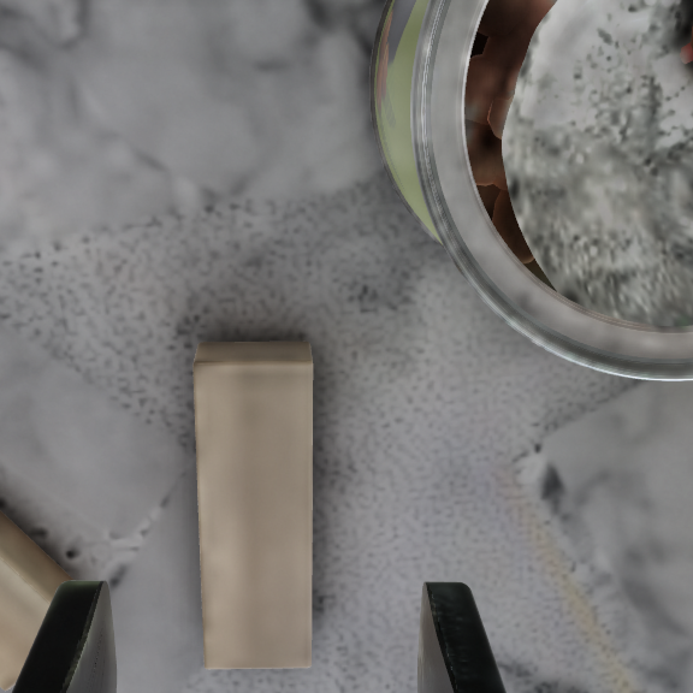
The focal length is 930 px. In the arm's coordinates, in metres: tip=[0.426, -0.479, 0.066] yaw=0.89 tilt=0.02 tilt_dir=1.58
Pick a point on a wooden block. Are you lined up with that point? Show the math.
Wooden block: at (274, 397)
Going straight down, the gripper lands at: (265, 466)
Gap right in the picture ≈ 0.002 m
Gap up in the picture ≈ 0.016 m
Picture right, in the arm's axes = (cos(yaw), sin(yaw)) = (cos(0.89), sin(0.89)) = (0.629, 0.777)
Picture up, in the arm's axes = (-sin(yaw), cos(yaw)) = (-0.777, 0.629)
Move = gap right * picture right + gap up * picture up = 0.002 * (0.629, 0.777) + 0.016 * (-0.777, 0.629) = (-0.011, 0.012) m
Goal = tip + move = (0.426, -0.479) + (-0.011, 0.012) = (0.415, -0.467) m
Length of the move = sqrt((-0.011)^2 + 0.012^2) = 0.016 m
Lined up (within 0.02 m)? 0.016 < 0.02, so yes
